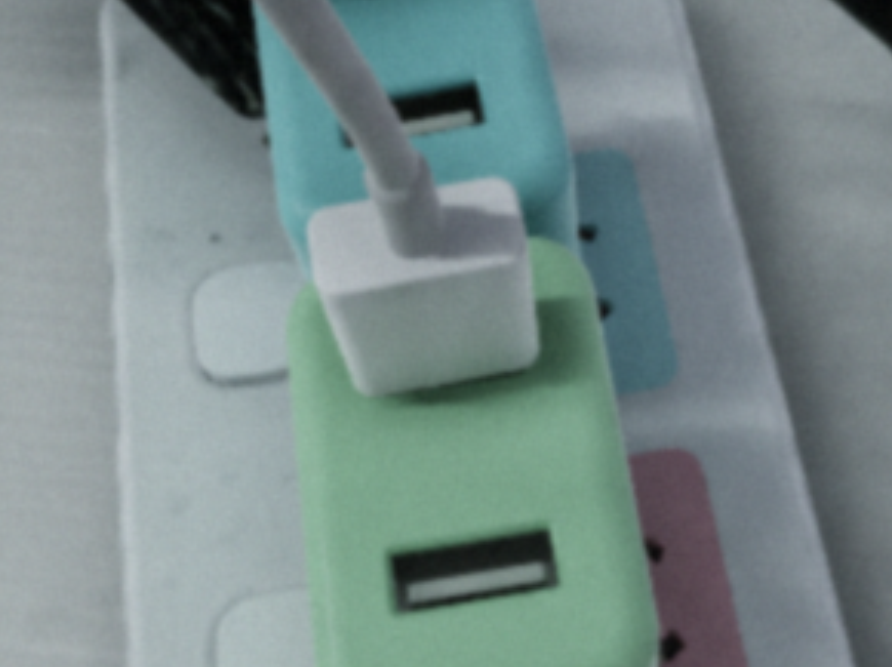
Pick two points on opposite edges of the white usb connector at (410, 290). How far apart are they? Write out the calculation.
True size ~ 1.4 cm
Edges: (323, 305), (530, 270)
Apparent size = sqrt((530 - 323)**2 + (305 - 270)**2) = 210 px
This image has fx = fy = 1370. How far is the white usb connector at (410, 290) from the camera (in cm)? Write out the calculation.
Distance = focal length * true size / apparent size = 1370 * 1.4 / 210 = 9.1 cm
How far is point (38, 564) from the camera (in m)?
0.18
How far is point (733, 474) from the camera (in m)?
0.15
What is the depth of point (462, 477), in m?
0.10
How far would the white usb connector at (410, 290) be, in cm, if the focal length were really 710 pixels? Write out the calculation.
Distance = focal length * true size / apparent size = 710 * 1.4 / 210 = 4.7 cm
